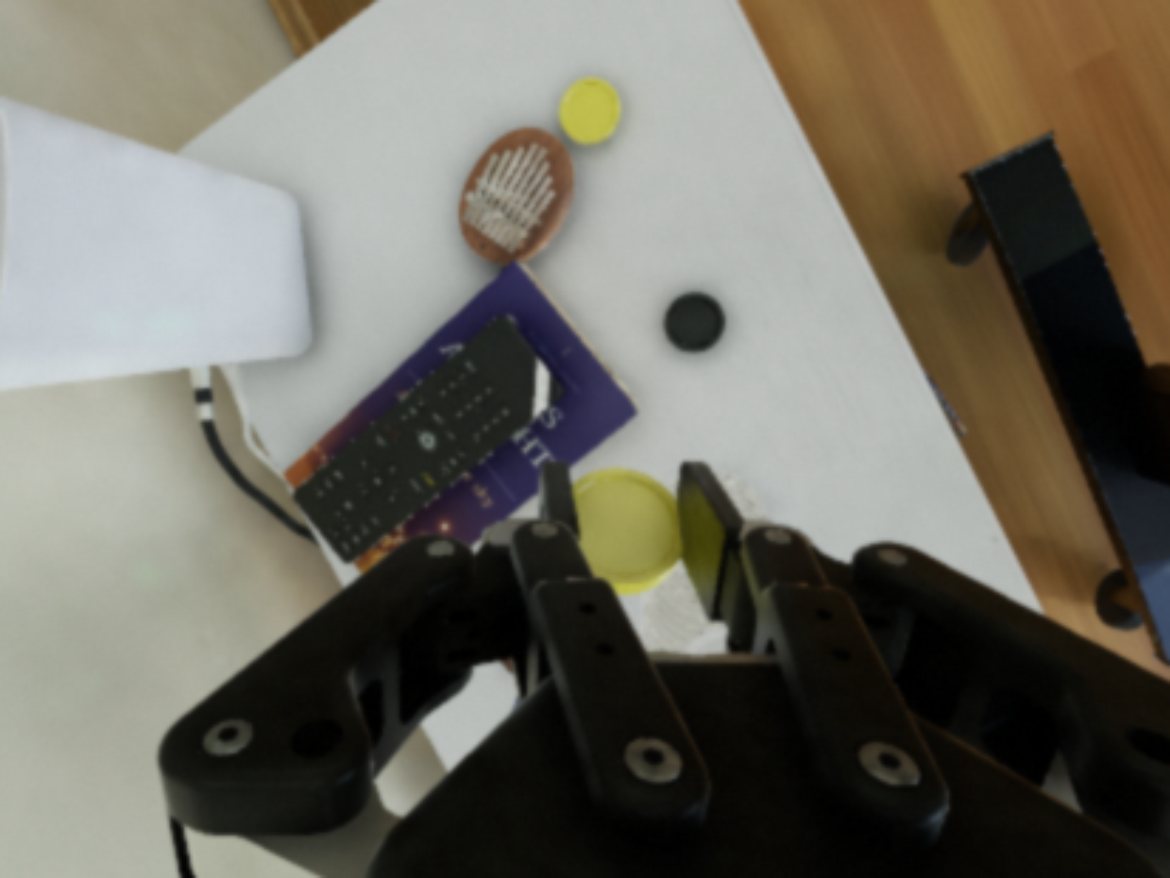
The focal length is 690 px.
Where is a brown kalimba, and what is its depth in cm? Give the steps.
Pixel: (531, 171)
Edge pixels: (485, 260), (548, 133)
Size in pixels = sqrt((548 - 485)**2 + (260 - 133)**2) = 142 px
True size ~ 7.3 cm
Distance = focal length * true size / size in pixels = 690 * 7.3 / 142 = 35.5 cm
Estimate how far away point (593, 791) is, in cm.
7.3
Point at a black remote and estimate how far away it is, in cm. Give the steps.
Pixel: (352, 505)
Edge pixels: (397, 402), (458, 478)
Size in pixels = sqrt((458 - 397)**2 + (478 - 402)**2) = 97 px
True size ~ 5.1 cm
Distance = focal length * true size / size in pixels = 690 * 5.1 / 97 = 36.3 cm
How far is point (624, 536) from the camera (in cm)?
16.9
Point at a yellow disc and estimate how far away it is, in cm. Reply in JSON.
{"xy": [582, 103], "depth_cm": 36.5}
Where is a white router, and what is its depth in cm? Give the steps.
Pixel: (69, 256)
Edge pixels: (12, 99), (44, 384)
Size in pixels = sqrt((44 - 12)**2 + (384 - 99)**2) = 287 px
True size ~ 9.5 cm
Distance = focal length * true size / size in pixels = 690 * 9.5 / 287 = 22.8 cm
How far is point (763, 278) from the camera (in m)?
0.368
